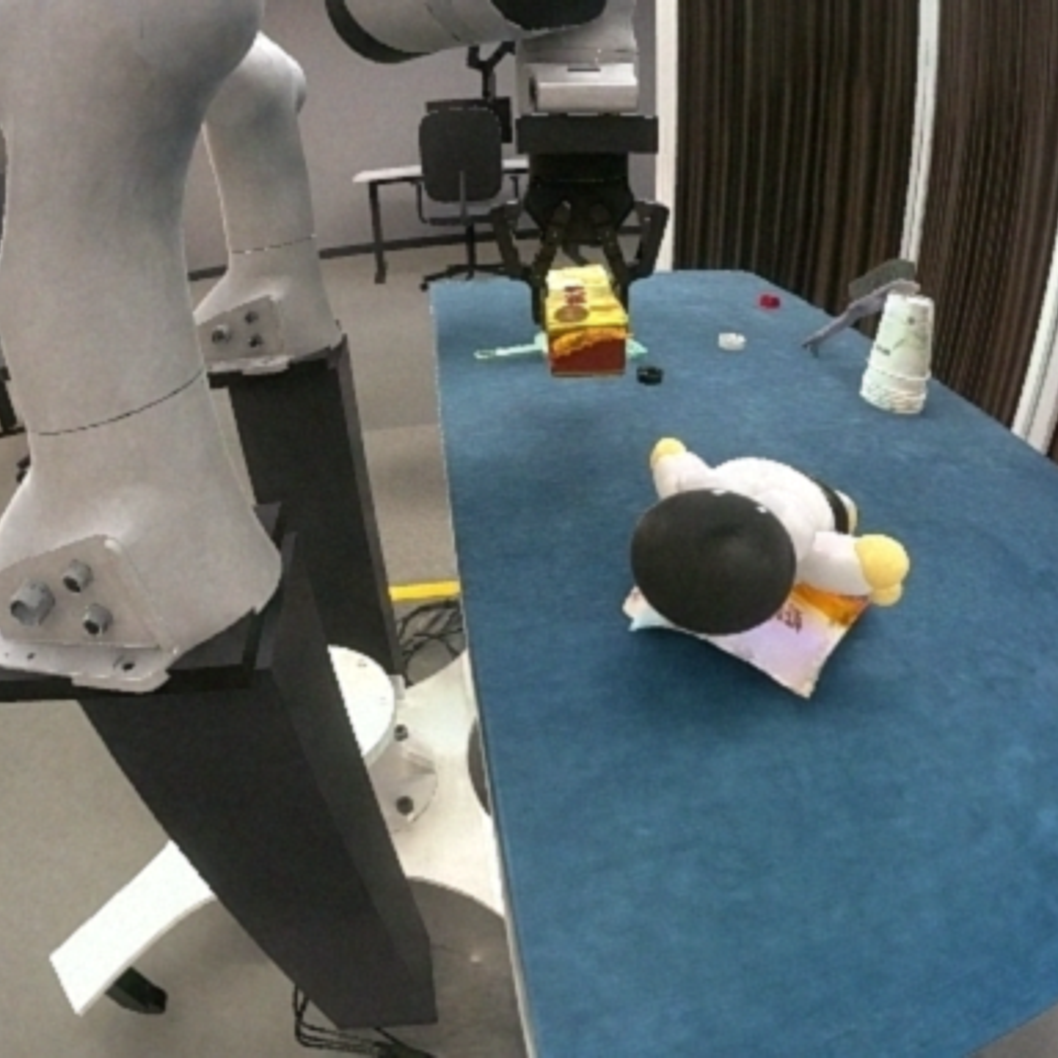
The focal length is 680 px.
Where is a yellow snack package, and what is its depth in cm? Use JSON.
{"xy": [588, 304], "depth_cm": 47.8}
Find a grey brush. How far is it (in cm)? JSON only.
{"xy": [872, 287], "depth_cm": 64.0}
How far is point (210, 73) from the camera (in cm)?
21.6
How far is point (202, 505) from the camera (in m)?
0.344
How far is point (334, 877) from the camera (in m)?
0.499
